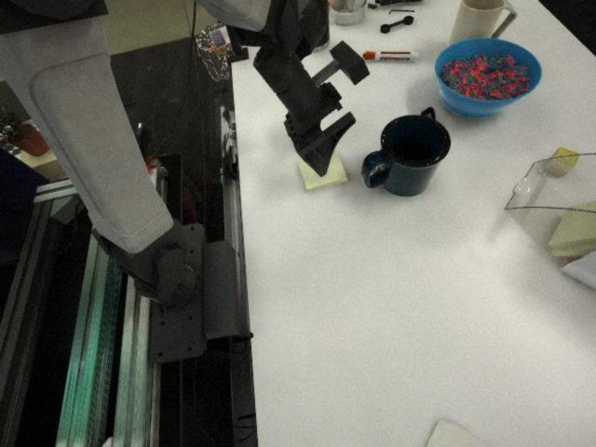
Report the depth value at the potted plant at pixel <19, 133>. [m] 0.614m
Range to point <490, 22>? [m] 0.582m
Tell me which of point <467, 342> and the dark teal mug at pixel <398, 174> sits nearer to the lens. point <467, 342>
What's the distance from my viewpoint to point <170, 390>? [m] 0.413m
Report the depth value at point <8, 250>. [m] 0.500m
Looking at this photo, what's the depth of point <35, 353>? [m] 0.460m
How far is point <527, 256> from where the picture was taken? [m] 0.447m
